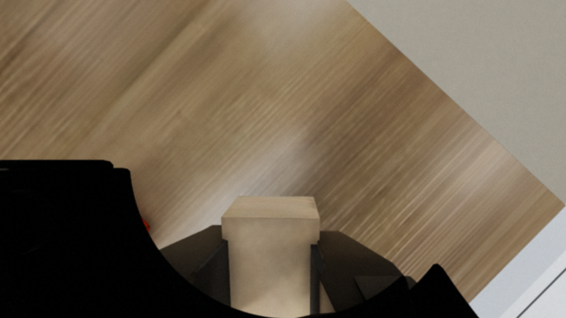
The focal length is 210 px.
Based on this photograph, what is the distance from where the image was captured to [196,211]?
128mm

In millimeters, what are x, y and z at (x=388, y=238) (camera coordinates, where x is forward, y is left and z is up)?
(120, -64, -47)

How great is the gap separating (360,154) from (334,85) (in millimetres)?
45

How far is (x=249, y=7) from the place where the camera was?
0.130 m

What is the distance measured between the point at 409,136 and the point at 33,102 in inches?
9.14

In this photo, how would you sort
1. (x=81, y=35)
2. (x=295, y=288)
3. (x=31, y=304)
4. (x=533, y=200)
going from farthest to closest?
(x=81, y=35), (x=533, y=200), (x=295, y=288), (x=31, y=304)

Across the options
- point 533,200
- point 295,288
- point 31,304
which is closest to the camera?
point 31,304

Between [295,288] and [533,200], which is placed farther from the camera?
[533,200]

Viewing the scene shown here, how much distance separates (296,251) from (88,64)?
6.63 inches

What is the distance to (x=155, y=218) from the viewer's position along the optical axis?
0.129 m

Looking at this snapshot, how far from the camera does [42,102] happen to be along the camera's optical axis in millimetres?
136

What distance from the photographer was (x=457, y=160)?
11.9 centimetres

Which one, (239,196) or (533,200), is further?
(533,200)

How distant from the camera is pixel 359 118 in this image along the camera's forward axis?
0.404ft

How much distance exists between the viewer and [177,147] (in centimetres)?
13.0

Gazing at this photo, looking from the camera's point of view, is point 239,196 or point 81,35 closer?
point 239,196

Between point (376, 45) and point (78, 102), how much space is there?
187 millimetres

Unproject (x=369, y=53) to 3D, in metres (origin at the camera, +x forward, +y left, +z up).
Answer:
(0.124, -0.053, 0.064)

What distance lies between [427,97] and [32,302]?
0.511 ft

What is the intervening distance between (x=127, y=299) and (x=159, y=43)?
15.7 centimetres

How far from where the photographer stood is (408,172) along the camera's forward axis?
120 mm

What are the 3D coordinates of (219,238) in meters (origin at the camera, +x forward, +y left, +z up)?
(0.061, 0.018, -0.023)

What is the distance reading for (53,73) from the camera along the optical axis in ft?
0.447
